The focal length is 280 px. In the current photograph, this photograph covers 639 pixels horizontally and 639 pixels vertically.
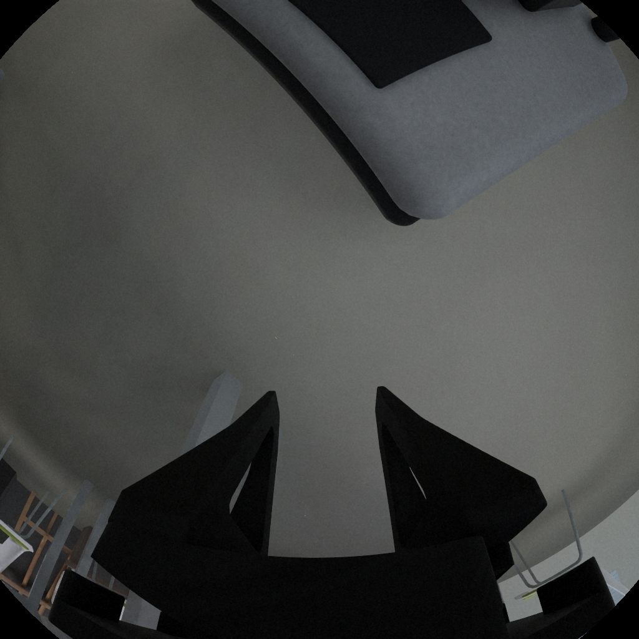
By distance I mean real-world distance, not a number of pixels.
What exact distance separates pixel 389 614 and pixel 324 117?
361mm

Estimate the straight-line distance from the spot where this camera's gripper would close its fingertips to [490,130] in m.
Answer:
0.270

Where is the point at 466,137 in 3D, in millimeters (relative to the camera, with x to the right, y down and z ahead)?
(132, -163, 194)

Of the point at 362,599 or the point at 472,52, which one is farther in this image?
the point at 472,52

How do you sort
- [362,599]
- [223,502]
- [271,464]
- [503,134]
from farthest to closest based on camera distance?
[503,134]
[271,464]
[223,502]
[362,599]

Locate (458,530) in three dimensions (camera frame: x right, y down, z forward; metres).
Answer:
(0.025, 0.038, 0.037)

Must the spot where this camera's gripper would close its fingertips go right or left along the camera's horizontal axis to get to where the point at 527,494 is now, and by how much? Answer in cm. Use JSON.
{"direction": "right", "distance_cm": 3.5}

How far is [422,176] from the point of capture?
0.216 meters

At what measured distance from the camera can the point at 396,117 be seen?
191 millimetres

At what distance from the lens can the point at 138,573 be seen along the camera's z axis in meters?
0.027

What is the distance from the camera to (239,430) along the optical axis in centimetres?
7.4

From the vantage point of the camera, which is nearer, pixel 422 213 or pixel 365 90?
pixel 365 90

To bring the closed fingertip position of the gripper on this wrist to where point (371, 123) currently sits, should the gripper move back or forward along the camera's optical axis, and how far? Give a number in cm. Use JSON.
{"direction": "forward", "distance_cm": 8.6}

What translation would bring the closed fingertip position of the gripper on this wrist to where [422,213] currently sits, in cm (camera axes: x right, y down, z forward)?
(9.5, -13.5, 13.1)

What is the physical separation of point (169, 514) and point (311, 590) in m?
0.028

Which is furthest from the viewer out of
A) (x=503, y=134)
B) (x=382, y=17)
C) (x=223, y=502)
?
(x=503, y=134)

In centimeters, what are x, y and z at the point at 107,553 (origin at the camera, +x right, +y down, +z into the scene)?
(-3.8, 4.2, 2.8)

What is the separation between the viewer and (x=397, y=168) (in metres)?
0.220

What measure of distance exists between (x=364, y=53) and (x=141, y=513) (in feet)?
0.958

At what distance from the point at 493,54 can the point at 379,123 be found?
0.157 meters

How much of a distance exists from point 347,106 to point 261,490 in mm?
274

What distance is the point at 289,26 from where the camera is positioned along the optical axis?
15.4 cm

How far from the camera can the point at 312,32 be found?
0.508 feet

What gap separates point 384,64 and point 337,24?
0.185ft

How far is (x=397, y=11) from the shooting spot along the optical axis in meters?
0.135

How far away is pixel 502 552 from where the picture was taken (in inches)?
1.57
